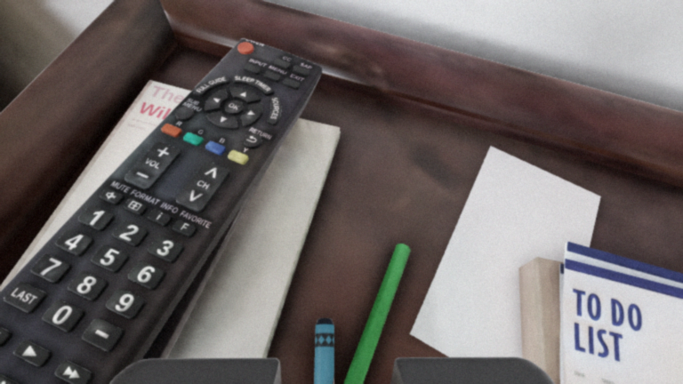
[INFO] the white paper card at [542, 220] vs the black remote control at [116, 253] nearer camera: the black remote control
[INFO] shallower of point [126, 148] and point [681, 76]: point [126, 148]
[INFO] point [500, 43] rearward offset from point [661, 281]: 8.8 centimetres
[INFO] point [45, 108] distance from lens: 19.5 centimetres
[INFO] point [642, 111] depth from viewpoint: 22.2 centimetres
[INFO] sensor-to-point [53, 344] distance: 11.4 centimetres
